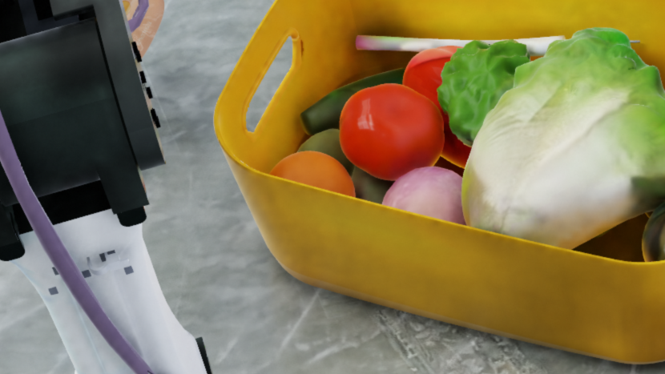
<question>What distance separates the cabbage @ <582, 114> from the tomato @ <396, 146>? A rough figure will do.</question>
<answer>12 cm</answer>
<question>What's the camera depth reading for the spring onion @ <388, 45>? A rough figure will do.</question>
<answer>118 cm</answer>
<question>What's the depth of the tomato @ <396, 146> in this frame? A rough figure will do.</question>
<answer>109 cm</answer>
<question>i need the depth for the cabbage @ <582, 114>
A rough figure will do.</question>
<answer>103 cm</answer>
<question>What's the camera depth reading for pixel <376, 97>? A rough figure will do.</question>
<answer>110 cm</answer>
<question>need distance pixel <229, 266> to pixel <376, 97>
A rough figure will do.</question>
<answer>15 cm</answer>
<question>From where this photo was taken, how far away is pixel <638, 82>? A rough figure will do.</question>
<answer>105 cm</answer>
